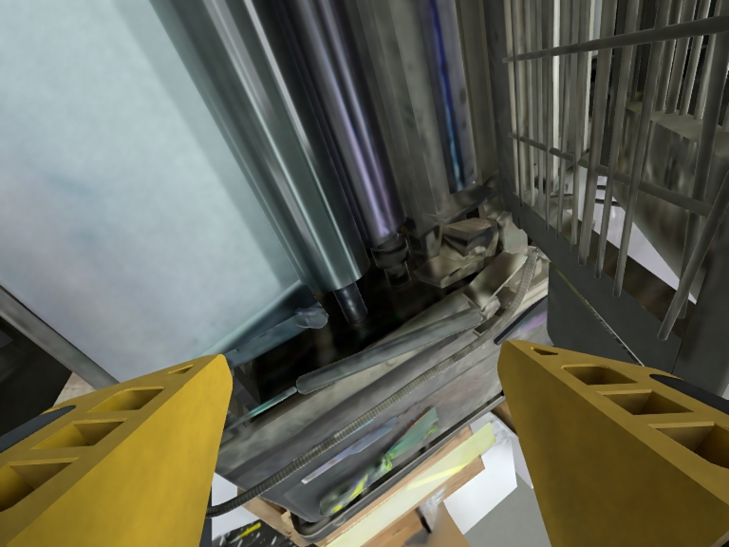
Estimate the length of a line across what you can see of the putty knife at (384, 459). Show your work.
Physical size ≈ 20.3 cm
Edge pixels: (318, 513), (438, 416)
Size in the image = √((438 - 318)² + (513 - 416)²) = 154 px
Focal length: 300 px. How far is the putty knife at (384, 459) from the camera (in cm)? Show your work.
Depth = focal length × physical size / size in the image = 300 × 20.3 / 154 = 39.5 cm
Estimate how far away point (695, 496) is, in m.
0.039
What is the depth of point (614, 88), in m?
0.268
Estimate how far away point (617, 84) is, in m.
0.262
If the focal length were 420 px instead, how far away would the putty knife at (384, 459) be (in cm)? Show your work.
Depth = focal length × physical size / size in the image = 420 × 20.3 / 154 = 55.4 cm
